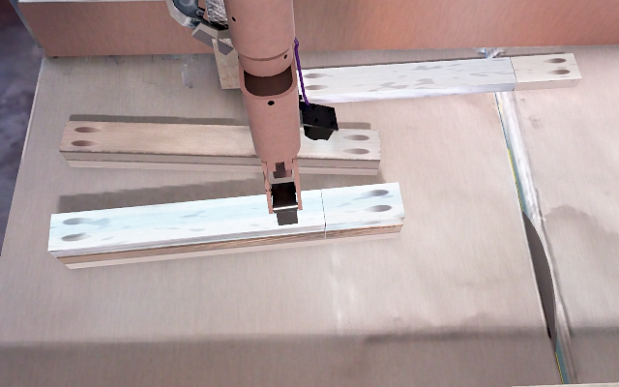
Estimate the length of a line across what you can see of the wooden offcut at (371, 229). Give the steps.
Actual size ≈ 8.9 cm
Endpoints: (325, 234), (402, 226)
Size in the image = √((402 - 325)² + (234 - 226)²) = 77 px
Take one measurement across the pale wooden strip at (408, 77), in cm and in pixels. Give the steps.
Actual size ≈ 4.6 cm
Endpoints: (408, 64), (410, 97)
Size in the image = √((410 - 408)² + (97 - 64)²) = 33 px
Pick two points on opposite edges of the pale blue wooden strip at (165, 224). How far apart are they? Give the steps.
Actual size ≈ 29.7 cm
Endpoints: (49, 236), (322, 210)
Size in the image = √((322 - 49)² + (236 - 210)²) = 274 px
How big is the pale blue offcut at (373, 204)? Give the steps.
Actual size ≈ 8.9 cm
Endpoints: (323, 210), (402, 202)
Size in the image = √((402 - 323)² + (210 - 202)²) = 79 px
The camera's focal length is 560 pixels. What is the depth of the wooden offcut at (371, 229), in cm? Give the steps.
Depth = focal length · actual size / size in the image = 560 · 8.9 / 77 = 64.7 cm
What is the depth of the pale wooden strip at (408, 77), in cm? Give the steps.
Depth = focal length · actual size / size in the image = 560 · 4.6 / 33 = 78.1 cm
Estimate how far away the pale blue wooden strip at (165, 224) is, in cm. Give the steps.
Depth = focal length · actual size / size in the image = 560 · 29.7 / 274 = 60.7 cm
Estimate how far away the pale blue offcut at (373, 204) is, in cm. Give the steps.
Depth = focal length · actual size / size in the image = 560 · 8.9 / 79 = 63.1 cm
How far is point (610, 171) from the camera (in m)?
0.720
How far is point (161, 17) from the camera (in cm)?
72.8
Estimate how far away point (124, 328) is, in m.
0.626
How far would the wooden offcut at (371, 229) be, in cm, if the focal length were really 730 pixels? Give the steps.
Depth = focal length · actual size / size in the image = 730 · 8.9 / 77 = 84.4 cm
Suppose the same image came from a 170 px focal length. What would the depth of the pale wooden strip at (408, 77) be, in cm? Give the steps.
Depth = focal length · actual size / size in the image = 170 · 4.6 / 33 = 23.7 cm
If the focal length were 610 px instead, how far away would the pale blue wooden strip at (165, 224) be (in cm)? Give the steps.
Depth = focal length · actual size / size in the image = 610 · 29.7 / 274 = 66.1 cm
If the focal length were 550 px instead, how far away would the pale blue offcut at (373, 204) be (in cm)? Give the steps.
Depth = focal length · actual size / size in the image = 550 · 8.9 / 79 = 62.0 cm
